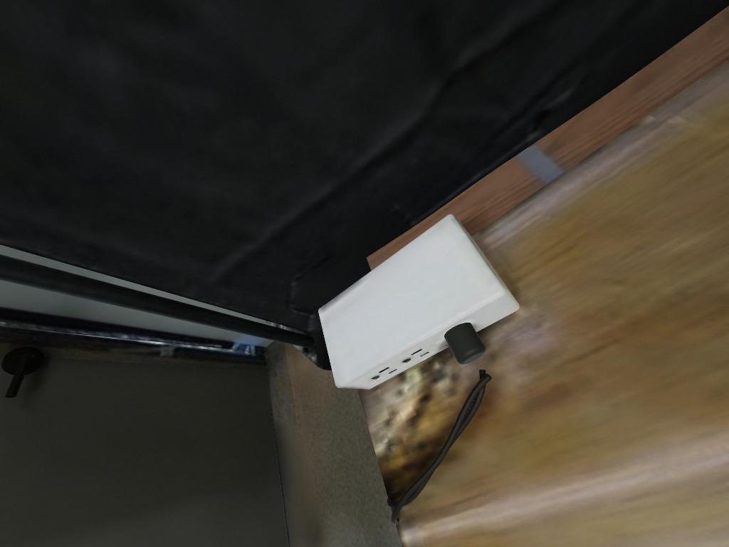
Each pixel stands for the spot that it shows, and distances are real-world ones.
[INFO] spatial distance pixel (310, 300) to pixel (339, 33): 13 inches.
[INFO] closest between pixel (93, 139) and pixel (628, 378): Pixel (628, 378).
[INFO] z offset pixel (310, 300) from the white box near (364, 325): 9 inches.
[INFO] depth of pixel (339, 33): 7 inches.
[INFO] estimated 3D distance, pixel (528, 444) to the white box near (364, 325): 5 inches.
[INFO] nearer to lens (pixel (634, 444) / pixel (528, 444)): Pixel (634, 444).
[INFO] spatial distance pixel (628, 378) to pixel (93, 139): 14 inches.
